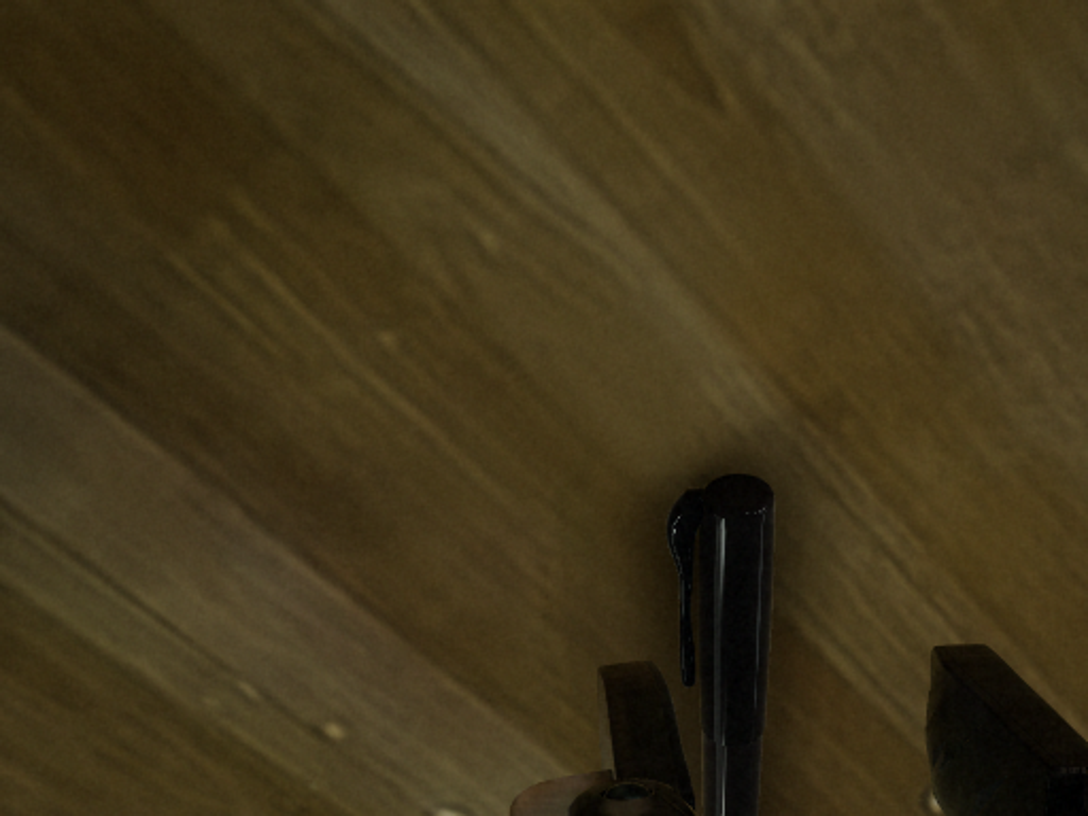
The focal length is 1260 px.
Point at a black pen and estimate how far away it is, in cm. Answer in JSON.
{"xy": [742, 791], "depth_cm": 23.2}
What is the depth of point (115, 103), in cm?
17.4
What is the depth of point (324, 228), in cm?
18.5
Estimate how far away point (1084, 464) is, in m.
0.211
